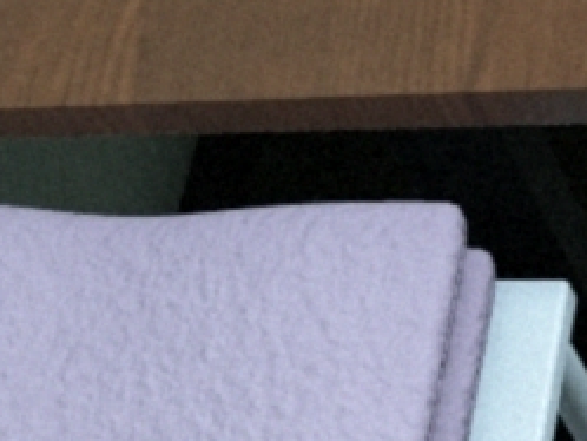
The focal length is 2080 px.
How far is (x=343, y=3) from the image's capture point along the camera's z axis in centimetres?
106.2

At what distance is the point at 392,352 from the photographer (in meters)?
0.994

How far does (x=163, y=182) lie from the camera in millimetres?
1856

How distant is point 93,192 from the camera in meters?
1.744

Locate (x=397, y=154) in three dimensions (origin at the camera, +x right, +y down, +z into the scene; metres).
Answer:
(0.068, -0.043, 1.381)

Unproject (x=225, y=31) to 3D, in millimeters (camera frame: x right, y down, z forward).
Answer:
(-35, -97, 1082)

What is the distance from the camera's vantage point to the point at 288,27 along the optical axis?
1067mm

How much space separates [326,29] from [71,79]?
144mm

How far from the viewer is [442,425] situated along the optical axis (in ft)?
3.332

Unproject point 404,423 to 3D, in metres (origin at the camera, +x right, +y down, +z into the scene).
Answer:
(0.051, 0.094, 0.973)

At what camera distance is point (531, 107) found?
3.289ft

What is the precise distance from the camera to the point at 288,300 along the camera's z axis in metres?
1.027

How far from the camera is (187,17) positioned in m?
1.097
